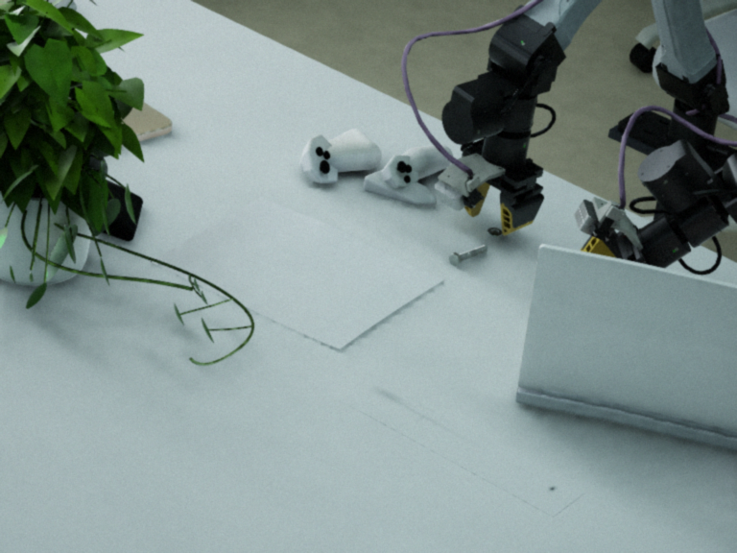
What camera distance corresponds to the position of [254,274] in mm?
3610

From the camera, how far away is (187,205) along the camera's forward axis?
373.1 centimetres

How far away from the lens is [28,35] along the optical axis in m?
3.37

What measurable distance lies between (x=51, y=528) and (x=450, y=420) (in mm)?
522

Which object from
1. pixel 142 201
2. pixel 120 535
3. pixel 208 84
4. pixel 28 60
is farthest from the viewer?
pixel 208 84

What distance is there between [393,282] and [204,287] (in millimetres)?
242

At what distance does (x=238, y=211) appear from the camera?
3.73m

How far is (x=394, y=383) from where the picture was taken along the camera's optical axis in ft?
11.31

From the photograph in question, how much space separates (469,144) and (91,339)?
56.8 centimetres

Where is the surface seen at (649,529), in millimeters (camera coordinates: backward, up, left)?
(-3262, -286, -317)

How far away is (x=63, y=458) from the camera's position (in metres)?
3.24

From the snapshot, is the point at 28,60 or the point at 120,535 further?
the point at 28,60

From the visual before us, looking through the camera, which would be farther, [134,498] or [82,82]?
[82,82]

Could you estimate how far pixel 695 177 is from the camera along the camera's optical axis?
11.367 feet

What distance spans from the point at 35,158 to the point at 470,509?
2.165 feet

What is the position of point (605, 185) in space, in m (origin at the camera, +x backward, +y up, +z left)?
(-5.414, 0.170, -0.443)

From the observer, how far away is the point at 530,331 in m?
3.36

